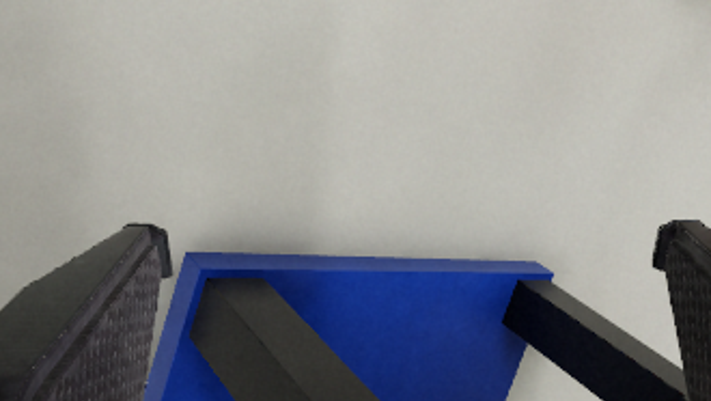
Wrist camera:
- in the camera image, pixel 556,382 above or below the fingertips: below
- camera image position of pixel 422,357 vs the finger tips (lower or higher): lower
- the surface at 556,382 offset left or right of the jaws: 6 centimeters to the right
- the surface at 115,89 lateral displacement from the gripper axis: 5 centimeters to the left
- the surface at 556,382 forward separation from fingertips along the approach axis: 11 centimeters
